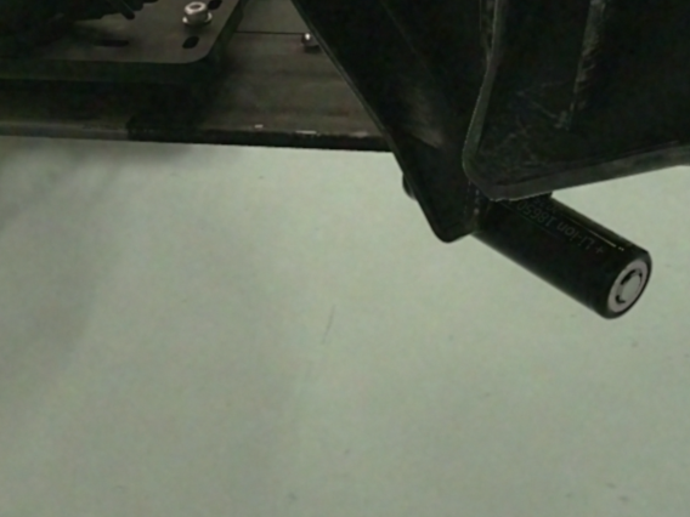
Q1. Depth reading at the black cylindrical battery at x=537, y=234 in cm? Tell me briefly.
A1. It's 27.5 cm away.

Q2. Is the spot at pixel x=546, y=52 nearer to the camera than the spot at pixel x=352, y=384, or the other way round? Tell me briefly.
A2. Closer: the spot at pixel x=546, y=52

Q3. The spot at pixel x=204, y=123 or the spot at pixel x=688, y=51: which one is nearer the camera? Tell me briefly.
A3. The spot at pixel x=688, y=51 sits closer.

